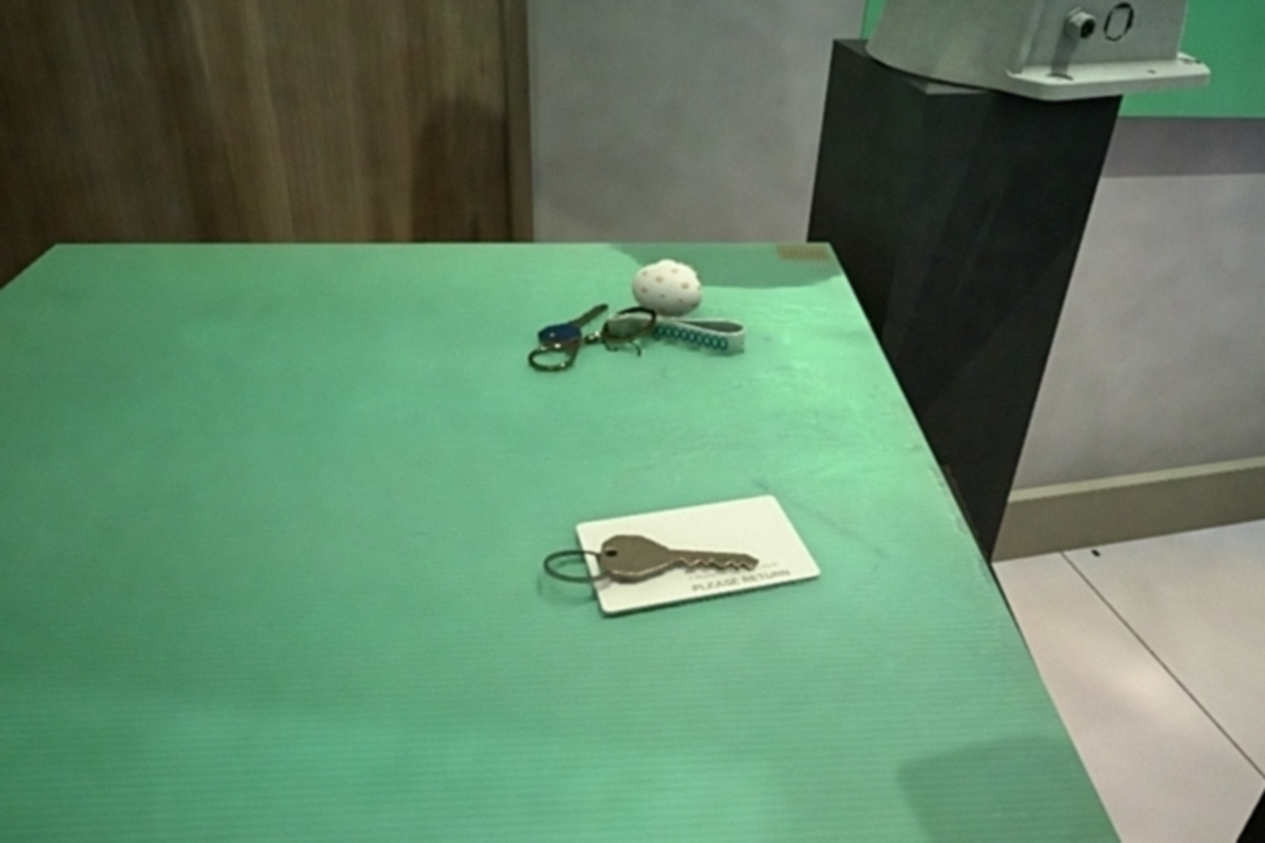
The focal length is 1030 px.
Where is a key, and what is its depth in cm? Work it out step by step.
Position in the image: (698, 561)
Edge pixels: (550, 576), (798, 535)
Size in pixels = √((798 - 550)² + (576 - 535)²) = 251 px
True size ≈ 10.2 cm
Depth = focal length × true size / size in pixels = 1030 × 10.2 / 251 = 41.9 cm
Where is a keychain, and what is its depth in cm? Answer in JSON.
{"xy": [657, 296], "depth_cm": 55.7}
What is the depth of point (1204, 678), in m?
1.236
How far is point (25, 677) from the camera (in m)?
0.341
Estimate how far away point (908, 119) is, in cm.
63.3
